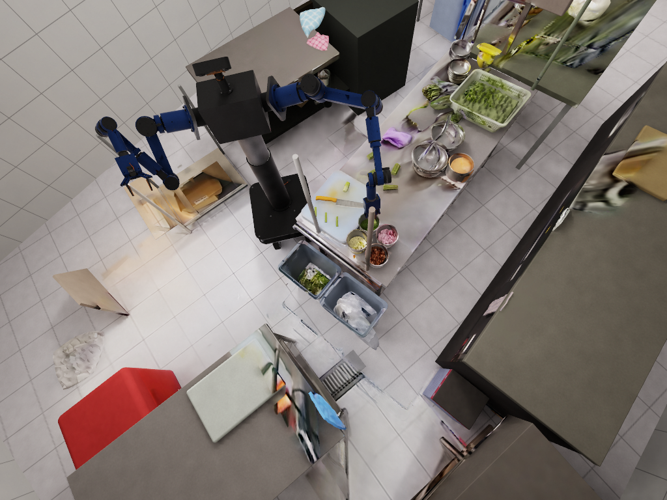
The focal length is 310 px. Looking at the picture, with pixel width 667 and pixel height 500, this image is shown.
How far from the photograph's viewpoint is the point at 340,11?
257.2 cm

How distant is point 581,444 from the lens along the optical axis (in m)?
1.490

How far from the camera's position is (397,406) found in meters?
2.317

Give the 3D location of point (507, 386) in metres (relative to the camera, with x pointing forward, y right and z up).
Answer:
(1.597, 0.886, -0.696)

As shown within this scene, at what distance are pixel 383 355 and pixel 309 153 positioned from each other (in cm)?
201.1

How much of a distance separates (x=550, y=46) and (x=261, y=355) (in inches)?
114.03

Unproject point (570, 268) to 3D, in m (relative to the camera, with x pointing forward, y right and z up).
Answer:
(1.769, 1.342, -0.105)

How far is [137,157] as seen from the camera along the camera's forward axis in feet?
5.126

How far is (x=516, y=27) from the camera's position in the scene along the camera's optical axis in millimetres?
2041

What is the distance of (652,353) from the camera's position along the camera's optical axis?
159.5 cm

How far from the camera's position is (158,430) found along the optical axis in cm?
160.6

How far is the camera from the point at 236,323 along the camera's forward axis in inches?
103.04

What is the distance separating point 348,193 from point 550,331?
1349mm

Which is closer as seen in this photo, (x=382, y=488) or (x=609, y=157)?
(x=609, y=157)

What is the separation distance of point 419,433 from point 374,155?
1.980 m

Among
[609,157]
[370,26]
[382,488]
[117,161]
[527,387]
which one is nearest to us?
[117,161]

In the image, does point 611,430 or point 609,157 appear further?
point 609,157
